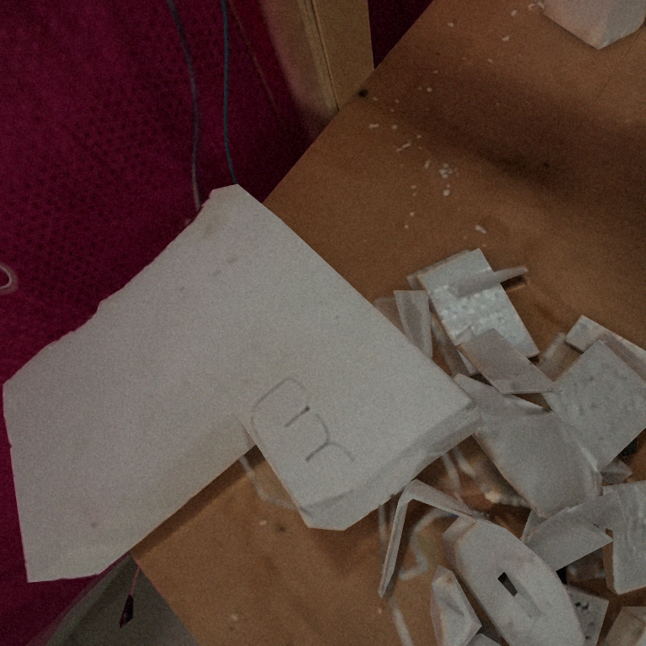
camera-nearest of the styrofoam offcut near (x=458, y=613) and point (x=479, y=265):
The styrofoam offcut near (x=458, y=613).
camera-nearest of point (x=126, y=433) and point (x=514, y=556):
Point (x=514, y=556).
camera-nearest of point (x=420, y=393) and point (x=237, y=362):
Point (x=420, y=393).
